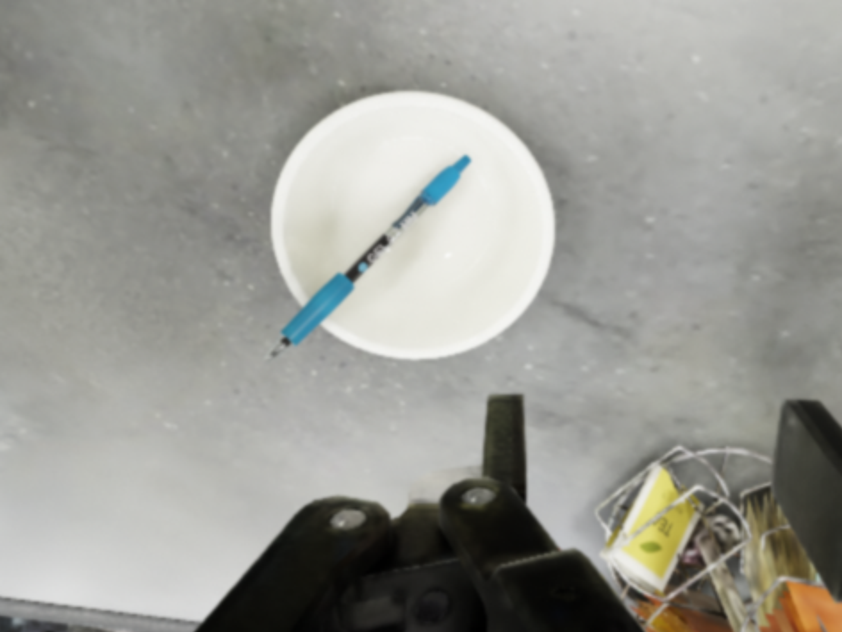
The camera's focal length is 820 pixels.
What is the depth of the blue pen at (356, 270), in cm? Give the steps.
Physical size ≈ 14.3 cm
Edges: (265, 362), (470, 157)
Size in the image = √((470 − 265)² + (362 − 157)²) = 290 px
Distance from the camera = focal length × physical size ÷ size in the image = 820 × 14.3 ÷ 290 = 40.4 cm
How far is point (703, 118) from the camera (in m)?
0.43
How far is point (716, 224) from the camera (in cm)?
45.9
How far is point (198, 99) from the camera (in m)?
0.41
